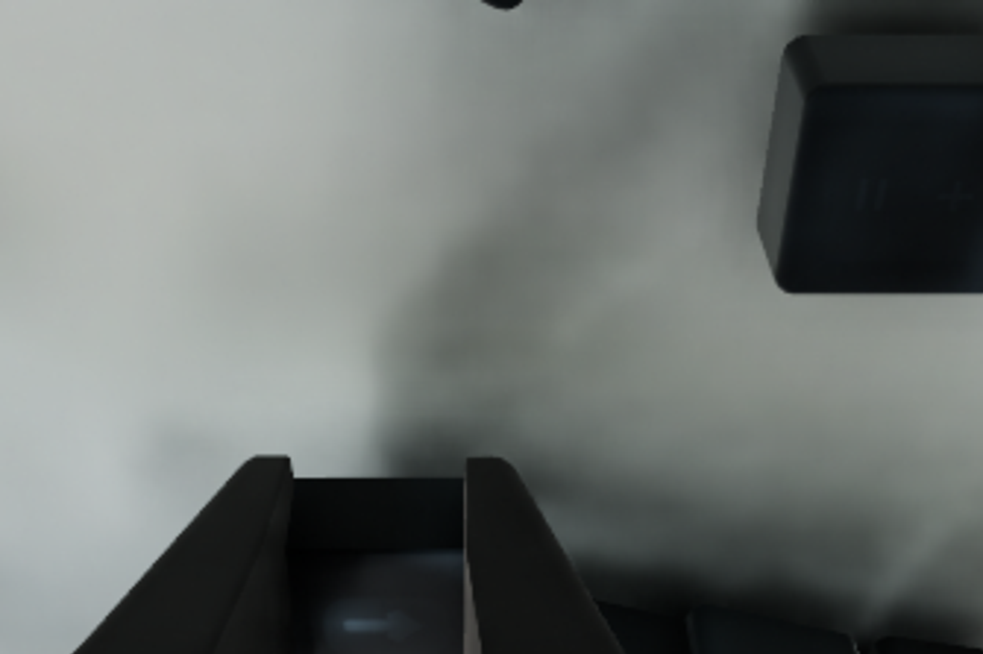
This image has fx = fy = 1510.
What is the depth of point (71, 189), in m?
0.108
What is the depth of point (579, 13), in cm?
10.0
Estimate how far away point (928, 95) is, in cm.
9.4
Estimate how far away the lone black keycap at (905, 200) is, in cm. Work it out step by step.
Actual size ≈ 1.7 cm
Endpoints: (905, 35), (905, 292)
Apparent size = 292 - 35 = 257 px
Distance = focal length × actual size / apparent size = 1510 × 1.7 / 257 = 10.0 cm
